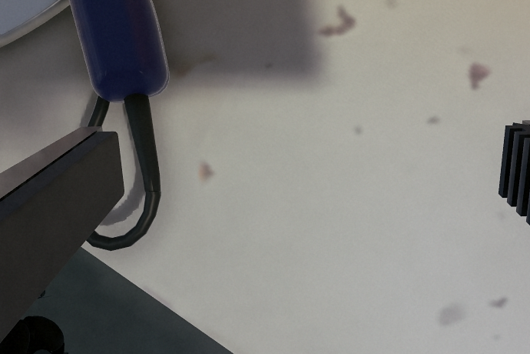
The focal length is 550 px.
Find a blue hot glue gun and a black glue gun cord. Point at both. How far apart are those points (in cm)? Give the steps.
Blue hot glue gun: pixel (124, 32), depth ≈ 16.8 cm
Black glue gun cord: pixel (151, 180), depth ≈ 16.9 cm
Offset in the image plane ≈ 4.6 cm
Depth offset = 16.9 - 16.8 = 0.1 cm
Distance = √(offset in the image plane² + depth offset²) = √(4.6² + 0.1²) = 4.6 cm
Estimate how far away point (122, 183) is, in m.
0.095
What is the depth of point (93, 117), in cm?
17.6
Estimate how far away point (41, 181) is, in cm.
6.8
